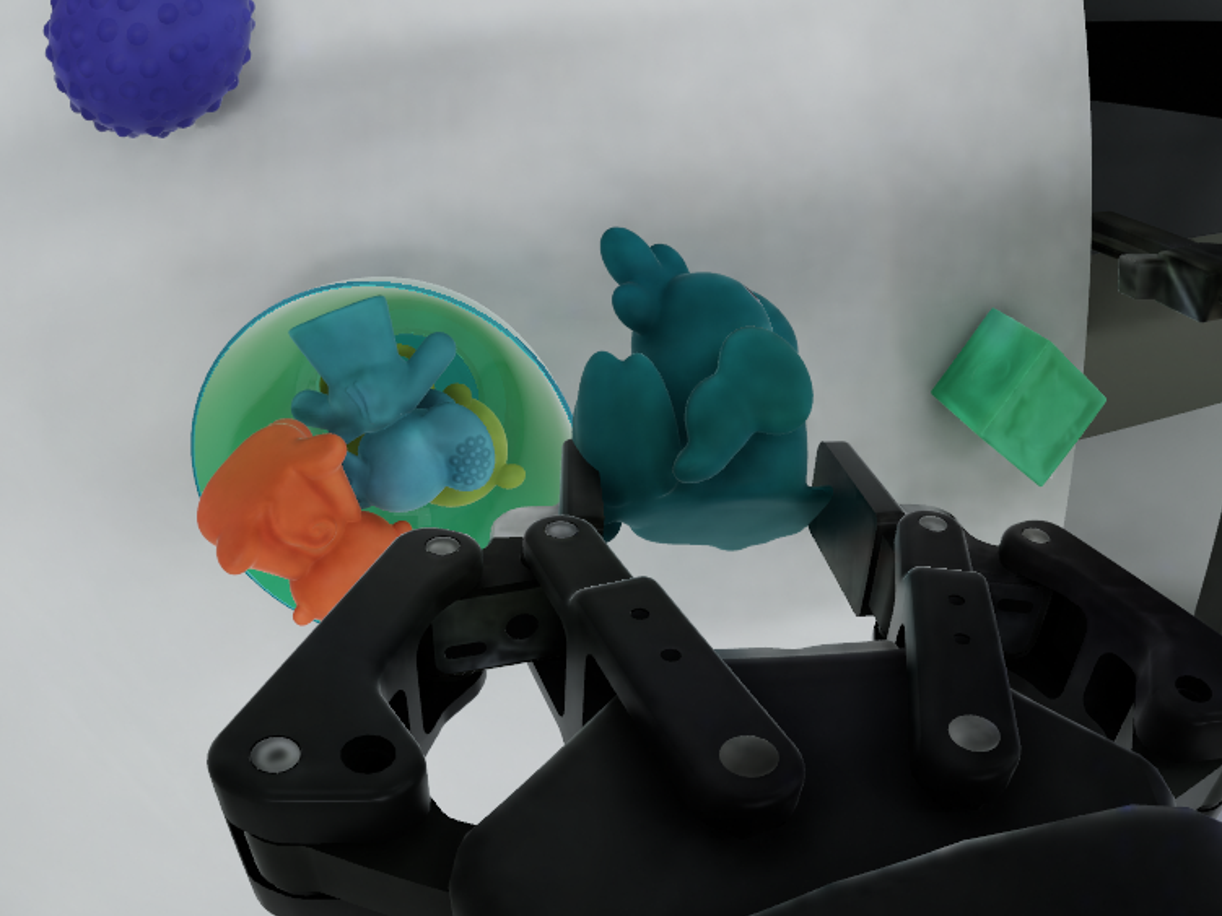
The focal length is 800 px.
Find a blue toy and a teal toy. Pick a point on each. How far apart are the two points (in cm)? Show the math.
Blue toy: at (422, 453), depth ≈ 30.3 cm
Teal toy: at (720, 456), depth ≈ 13.8 cm
Difference in the image plane ≈ 8.5 cm
Depth difference = 30.3 − 13.8 = 16.5 cm
Straight-line distance = √(difference in the image plane² + depth difference²) = √(8.5² + 16.5²) = 18.6 cm
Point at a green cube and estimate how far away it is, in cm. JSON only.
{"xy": [1012, 412], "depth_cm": 32.4}
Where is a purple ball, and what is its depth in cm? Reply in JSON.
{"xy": [134, 0], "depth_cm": 22.6}
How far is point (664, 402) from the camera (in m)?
0.145
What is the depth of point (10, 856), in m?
0.497
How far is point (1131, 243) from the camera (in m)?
0.377
